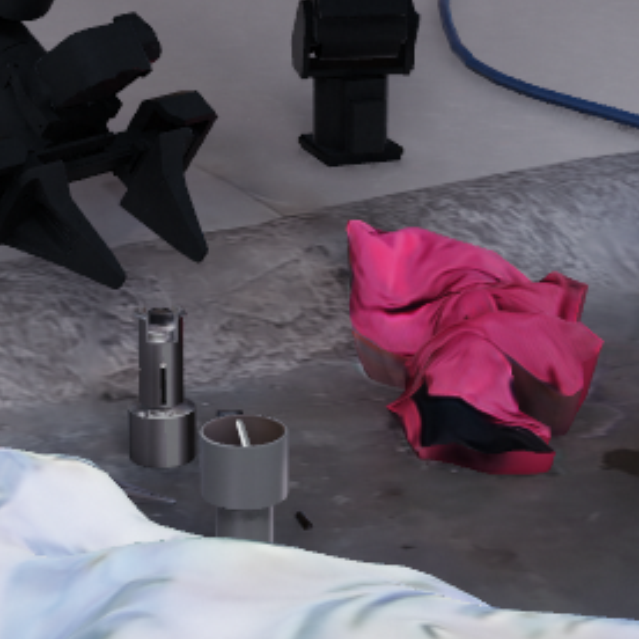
How far into the scene is pixel column 214, row 15, counting from the camera in feet?
7.4 ft
Could you check which is nearer to the camera, pixel column 320, row 503 or pixel column 186, row 302?
Pixel column 320, row 503
Report the depth value at the pink rag at column 447, row 297. I need it in feet.
4.7 ft
Estimate the distance from the camera to pixel column 436, row 522. I need it in feet.
4.1 ft
Where along the depth axis is pixel column 267, row 239, counting from the camera in feet?
5.2 ft
ok so pixel column 91, row 325 and pixel column 346, row 100, which one is further away from the camera in this shot
Pixel column 346, row 100
If I drew a straight line from pixel column 346, row 100 to the pink rag at column 447, row 297, how long would it be in feet?
1.1 ft
What distance separates pixel column 186, row 302 from pixel column 267, row 239 in feet?
0.3 ft
